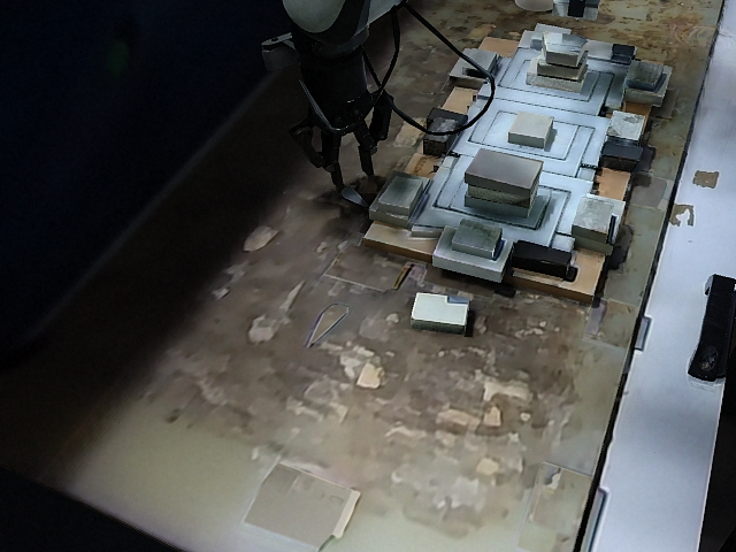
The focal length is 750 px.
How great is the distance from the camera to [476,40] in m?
1.265

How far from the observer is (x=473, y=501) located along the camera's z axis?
70.7cm

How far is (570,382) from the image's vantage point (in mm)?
789

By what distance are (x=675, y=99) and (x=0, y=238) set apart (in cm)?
93.6

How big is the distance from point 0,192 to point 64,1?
221 mm

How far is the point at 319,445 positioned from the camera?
0.760 meters

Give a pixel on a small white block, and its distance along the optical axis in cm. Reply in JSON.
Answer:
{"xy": [432, 312], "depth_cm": 84.4}

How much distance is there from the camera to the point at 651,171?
1.006 m

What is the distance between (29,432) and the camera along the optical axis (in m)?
0.796

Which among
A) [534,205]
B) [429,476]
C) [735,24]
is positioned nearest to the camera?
[429,476]

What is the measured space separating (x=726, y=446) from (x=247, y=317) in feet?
4.301

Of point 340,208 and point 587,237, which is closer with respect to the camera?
point 587,237

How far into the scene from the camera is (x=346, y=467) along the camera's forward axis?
74.1cm

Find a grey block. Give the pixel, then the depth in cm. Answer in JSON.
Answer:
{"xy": [504, 197], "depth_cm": 90.7}

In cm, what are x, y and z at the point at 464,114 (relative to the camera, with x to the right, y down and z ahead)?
(13.7, -23.0, 106.5)

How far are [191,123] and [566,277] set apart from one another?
57.9cm

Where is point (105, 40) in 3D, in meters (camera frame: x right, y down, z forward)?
(-0.313, -0.280, 0.889)

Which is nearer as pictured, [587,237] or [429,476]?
[429,476]

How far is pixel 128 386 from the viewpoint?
2.716 feet

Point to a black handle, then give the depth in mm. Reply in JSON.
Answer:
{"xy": [702, 363], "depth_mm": 793}
